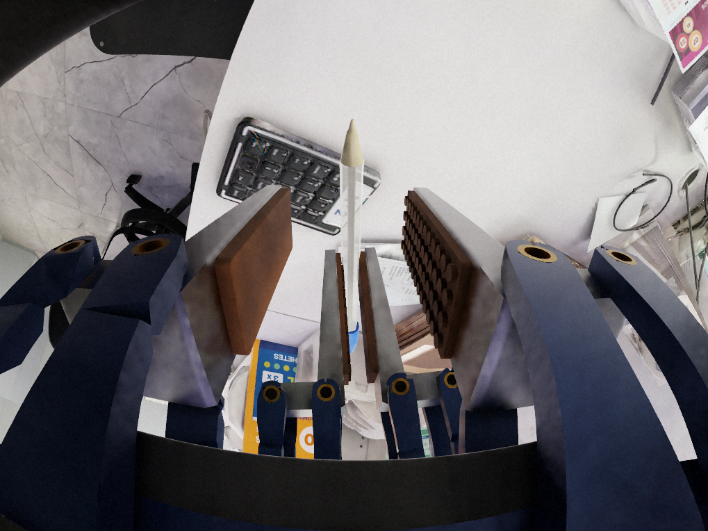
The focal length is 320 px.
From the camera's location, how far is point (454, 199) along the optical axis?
1.060ft

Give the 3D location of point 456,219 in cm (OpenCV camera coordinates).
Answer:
(2.2, -1.0, 6.7)

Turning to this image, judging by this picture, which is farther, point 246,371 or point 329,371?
point 246,371

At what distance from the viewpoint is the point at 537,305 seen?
0.090ft

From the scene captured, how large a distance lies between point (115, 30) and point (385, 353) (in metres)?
0.860

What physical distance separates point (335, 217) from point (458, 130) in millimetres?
149

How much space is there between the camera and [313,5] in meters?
0.166

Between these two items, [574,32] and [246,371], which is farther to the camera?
[246,371]

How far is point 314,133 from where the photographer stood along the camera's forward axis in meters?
0.257

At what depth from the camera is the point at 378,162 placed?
0.285 metres

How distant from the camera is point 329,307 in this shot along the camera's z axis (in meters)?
0.123

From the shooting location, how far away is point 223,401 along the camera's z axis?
5.2 centimetres

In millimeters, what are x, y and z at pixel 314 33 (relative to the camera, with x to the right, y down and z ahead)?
(-28, -163, 184)

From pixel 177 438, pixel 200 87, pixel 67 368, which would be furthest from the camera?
pixel 200 87

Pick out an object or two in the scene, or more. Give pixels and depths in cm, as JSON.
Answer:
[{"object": "pen", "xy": [349, 177], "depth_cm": 9.9}, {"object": "office chair", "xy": [169, 222], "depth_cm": 118.6}, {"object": "loose white slip", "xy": [604, 209], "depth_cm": 31.5}]

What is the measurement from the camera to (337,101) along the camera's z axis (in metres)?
0.233

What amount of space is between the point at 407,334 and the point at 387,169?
320 mm

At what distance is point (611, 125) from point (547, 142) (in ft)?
0.254
